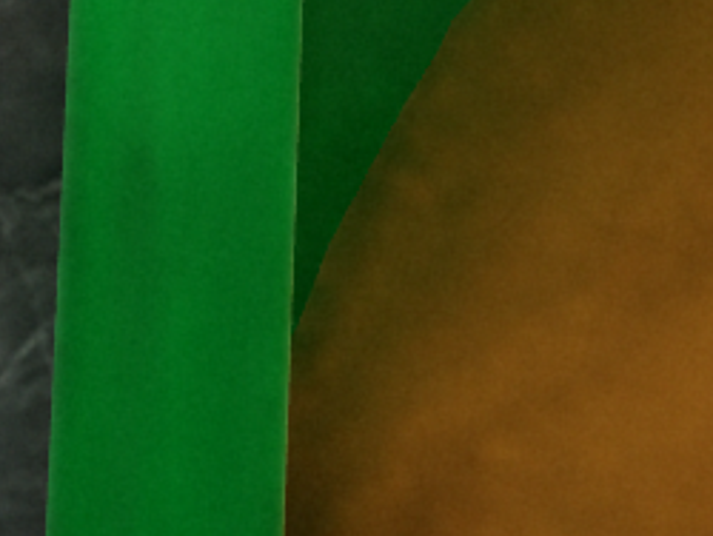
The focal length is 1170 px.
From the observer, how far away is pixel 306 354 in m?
0.11

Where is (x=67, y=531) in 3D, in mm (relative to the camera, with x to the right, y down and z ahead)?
(-18, 17, 71)

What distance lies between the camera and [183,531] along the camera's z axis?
70mm

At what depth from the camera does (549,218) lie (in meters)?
0.11

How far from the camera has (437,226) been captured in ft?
0.39

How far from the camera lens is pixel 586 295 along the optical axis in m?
0.11

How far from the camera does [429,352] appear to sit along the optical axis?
106mm

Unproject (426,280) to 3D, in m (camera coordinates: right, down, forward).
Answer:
(0.006, 0.001, 0.112)

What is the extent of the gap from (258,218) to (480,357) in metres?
0.04

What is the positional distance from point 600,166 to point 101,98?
5.7 cm

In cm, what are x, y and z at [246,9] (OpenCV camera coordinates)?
(-0.7, -1.6, 7.4)

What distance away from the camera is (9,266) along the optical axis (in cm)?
16.7

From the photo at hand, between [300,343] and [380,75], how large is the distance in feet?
0.25

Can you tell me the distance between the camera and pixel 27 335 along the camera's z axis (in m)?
0.17

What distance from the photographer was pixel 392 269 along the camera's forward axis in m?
0.12
